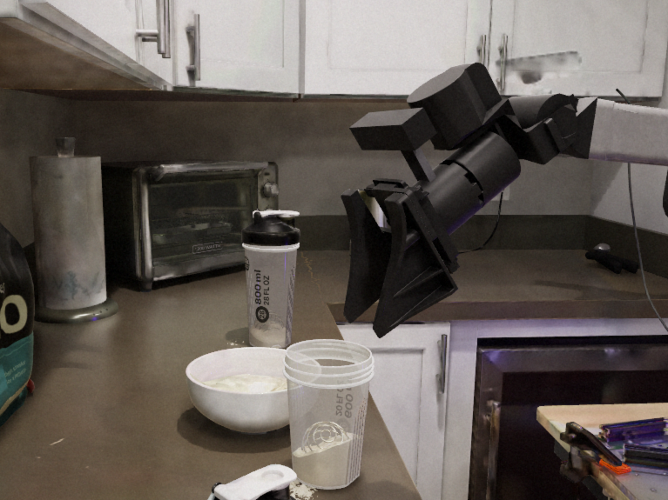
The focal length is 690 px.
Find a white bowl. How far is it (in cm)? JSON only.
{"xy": [251, 416], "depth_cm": 76.7}
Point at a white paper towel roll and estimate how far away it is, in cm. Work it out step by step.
Pixel: (68, 248)
Opposite edges: (64, 157), (71, 309)
Size in the image = sqrt((71 - 64)^2 + (309 - 157)^2) = 152 px
Physical size ≈ 28.1 cm
Distance from the camera = focal length * physical size / size in the image = 690 * 28.1 / 152 = 127.6 cm
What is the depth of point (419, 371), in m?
1.490
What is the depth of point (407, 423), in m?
1.512
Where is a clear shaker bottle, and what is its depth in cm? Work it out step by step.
Pixel: (261, 267)
Opposite edges: (246, 296), (294, 295)
Size in the image = sqrt((294 - 246)^2 + (296 - 295)^2) = 48 px
Physical size ≈ 7.9 cm
Distance from the camera = focal length * physical size / size in the image = 690 * 7.9 / 48 = 113.6 cm
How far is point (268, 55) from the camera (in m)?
1.585
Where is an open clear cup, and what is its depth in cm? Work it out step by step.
Pixel: (334, 448)
Opposite edges: (328, 339), (328, 489)
Size in the image = 489 - 339 = 150 px
Physical size ≈ 15.5 cm
Distance from the camera = focal length * physical size / size in the image = 690 * 15.5 / 150 = 71.3 cm
